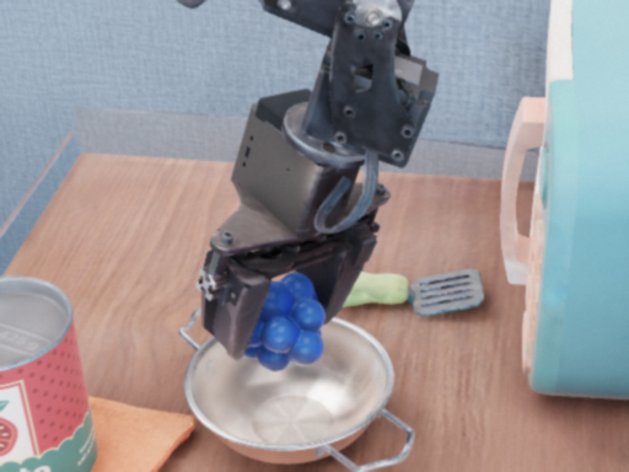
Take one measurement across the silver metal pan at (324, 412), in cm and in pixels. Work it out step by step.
Actual span ≈ 9.6 cm
Edge pixels: (184, 382), (389, 397)
Span in the image = √((389 - 184)² + (397 - 382)²) = 206 px
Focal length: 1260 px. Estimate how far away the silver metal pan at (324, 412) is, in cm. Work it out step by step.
Depth = focal length · actual span / span in the image = 1260 · 9.6 / 206 = 58.7 cm
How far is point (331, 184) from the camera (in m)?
0.518
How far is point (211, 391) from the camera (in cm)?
60.6
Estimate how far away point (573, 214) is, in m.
0.527
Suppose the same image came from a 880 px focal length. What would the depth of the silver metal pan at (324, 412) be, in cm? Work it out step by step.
Depth = focal length · actual span / span in the image = 880 · 9.6 / 206 = 41.0 cm
